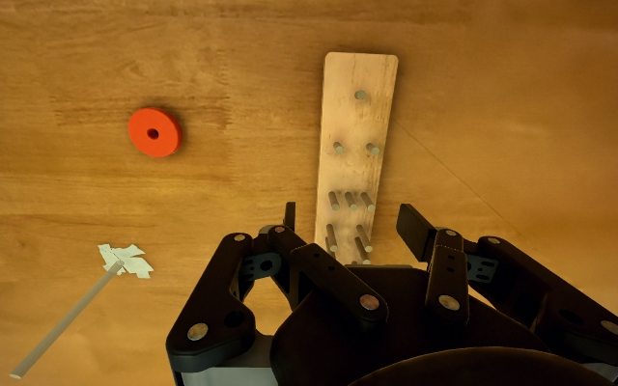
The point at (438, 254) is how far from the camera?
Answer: 0.098 m
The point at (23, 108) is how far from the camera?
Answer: 0.184 m
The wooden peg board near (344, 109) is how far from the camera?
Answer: 0.180 m
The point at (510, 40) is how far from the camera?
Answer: 0.177 m
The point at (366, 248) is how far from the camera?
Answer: 0.188 m
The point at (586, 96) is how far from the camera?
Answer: 0.193 m
